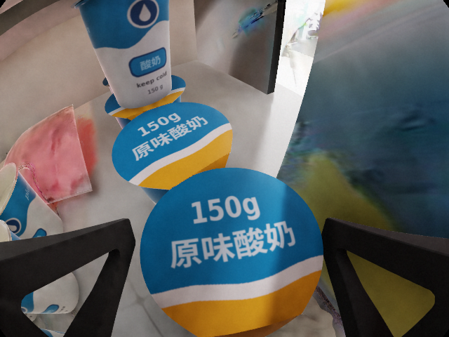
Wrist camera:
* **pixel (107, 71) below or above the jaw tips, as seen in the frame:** above
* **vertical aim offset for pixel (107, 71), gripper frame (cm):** 8 up
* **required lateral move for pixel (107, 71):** left
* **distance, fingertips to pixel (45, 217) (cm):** 19
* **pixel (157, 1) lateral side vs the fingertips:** left
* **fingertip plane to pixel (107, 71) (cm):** 5
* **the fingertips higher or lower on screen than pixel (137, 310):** higher
